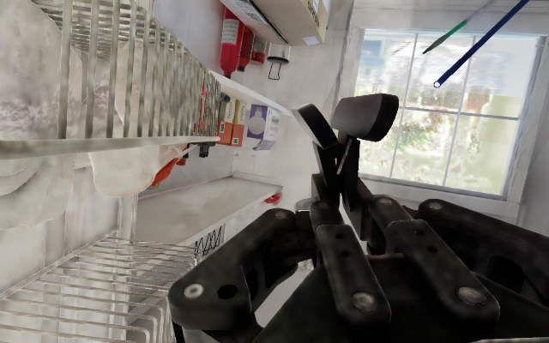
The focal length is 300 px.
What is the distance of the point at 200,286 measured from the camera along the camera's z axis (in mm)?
84

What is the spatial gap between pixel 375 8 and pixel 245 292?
157.6 centimetres

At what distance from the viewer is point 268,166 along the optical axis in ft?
5.21

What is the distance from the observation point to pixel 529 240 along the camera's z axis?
96mm

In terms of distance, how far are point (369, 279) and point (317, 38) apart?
126.3 centimetres

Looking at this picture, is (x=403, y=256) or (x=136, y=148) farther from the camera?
(x=136, y=148)

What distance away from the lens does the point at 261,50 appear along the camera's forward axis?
1458 millimetres

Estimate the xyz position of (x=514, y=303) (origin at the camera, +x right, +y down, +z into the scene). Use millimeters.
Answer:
(61, 34, 76)

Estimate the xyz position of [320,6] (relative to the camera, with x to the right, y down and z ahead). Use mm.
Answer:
(171, -615, 1111)

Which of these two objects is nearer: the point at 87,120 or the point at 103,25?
the point at 87,120

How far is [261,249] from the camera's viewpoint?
0.343 ft

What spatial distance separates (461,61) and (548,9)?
40.9 cm

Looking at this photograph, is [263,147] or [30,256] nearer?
[30,256]

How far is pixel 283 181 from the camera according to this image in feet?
5.16

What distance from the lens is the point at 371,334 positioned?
2.65 inches

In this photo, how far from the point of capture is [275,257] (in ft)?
0.40

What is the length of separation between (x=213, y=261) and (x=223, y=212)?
0.86 metres

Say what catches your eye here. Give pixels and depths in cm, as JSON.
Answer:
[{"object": "purple led bulb box", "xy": [264, 131], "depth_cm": 115.8}, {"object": "tea box", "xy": [243, 105], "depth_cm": 108.9}]
